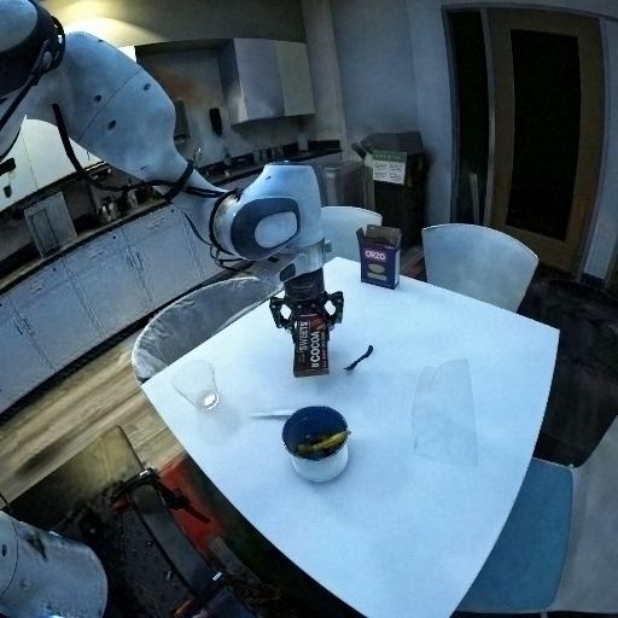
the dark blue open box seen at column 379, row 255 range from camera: 0.81 meters
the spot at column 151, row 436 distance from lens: 1.32 meters
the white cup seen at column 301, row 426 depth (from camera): 0.47 meters
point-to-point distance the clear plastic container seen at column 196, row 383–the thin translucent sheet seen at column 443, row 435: 0.50 meters
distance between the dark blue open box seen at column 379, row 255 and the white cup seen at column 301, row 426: 0.53 meters
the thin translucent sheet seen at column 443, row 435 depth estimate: 0.46 meters
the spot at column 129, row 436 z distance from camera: 1.32 meters
